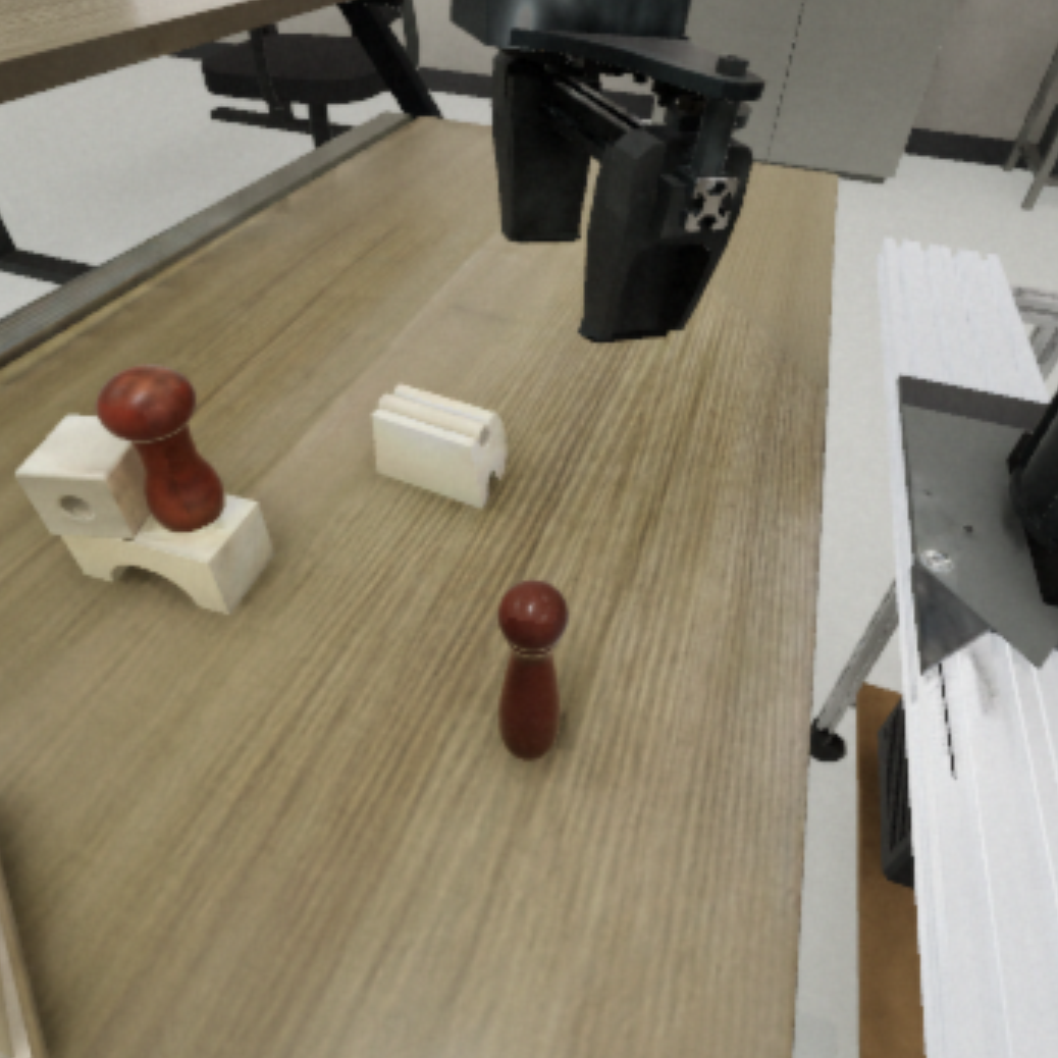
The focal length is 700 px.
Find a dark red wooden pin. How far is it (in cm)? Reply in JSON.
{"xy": [120, 405], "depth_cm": 20.7}
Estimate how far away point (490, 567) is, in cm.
27.2
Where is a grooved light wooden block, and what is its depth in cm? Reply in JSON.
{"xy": [460, 472], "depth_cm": 28.6}
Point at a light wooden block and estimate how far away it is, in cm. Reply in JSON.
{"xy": [233, 567], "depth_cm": 24.8}
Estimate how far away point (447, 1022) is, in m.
0.17
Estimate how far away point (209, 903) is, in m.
0.18
